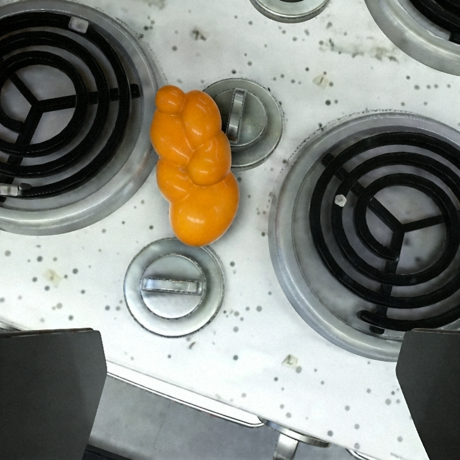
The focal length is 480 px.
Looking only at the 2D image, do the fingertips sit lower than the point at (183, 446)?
Nope.
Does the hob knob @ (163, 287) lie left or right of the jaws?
From the hand's current position, the hob knob @ (163, 287) is to the left.
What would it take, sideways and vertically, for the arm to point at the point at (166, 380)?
In the plane perpendicular to the gripper's axis, the tool must move to align with the point at (166, 380) by 3.7 cm to the left and 12.6 cm down.
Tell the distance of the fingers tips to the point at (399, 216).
Measured at the fingertips, my distance to the point at (399, 216) is 18.5 cm.
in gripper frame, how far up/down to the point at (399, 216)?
The up/down move of the end effector in its own frame that lines it up with the point at (399, 216) is 5.8 cm down.
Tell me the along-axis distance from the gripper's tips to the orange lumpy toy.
The forward offset of the orange lumpy toy from the gripper's fingertips along the tool axis is 15.4 cm.
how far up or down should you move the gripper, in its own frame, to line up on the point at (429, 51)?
The up/down offset of the point at (429, 51) from the tool axis, in the gripper's own frame, is 1.3 cm up.
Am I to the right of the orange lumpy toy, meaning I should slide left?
Yep
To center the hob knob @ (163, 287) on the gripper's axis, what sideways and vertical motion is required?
To center the hob knob @ (163, 287) on the tool axis, the gripper moves 3.7 cm to the left and 7.7 cm down.
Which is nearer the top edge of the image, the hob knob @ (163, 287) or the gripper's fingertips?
The hob knob @ (163, 287) is nearer the top of the image than the gripper's fingertips.
